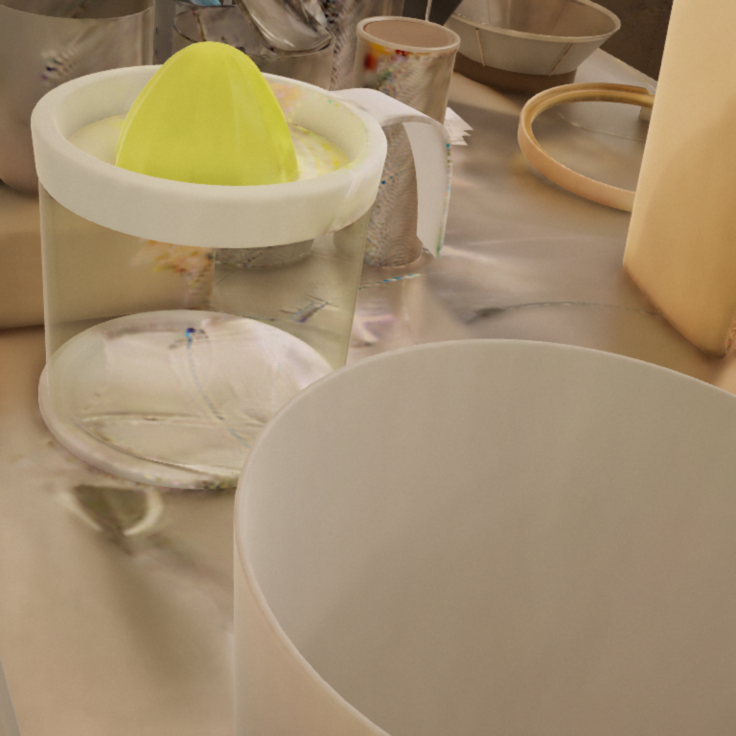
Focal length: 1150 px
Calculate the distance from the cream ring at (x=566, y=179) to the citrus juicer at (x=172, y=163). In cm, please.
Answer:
46.2
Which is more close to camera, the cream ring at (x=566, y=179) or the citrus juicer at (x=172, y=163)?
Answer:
citrus juicer
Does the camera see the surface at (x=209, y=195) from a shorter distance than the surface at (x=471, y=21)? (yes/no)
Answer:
Yes
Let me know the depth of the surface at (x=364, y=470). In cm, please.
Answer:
29.7
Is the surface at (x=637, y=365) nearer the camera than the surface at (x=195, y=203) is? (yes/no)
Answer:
Yes
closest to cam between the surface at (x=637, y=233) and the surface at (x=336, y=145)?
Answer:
surface at (x=336, y=145)
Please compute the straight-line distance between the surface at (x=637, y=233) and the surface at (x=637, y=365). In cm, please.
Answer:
47.6
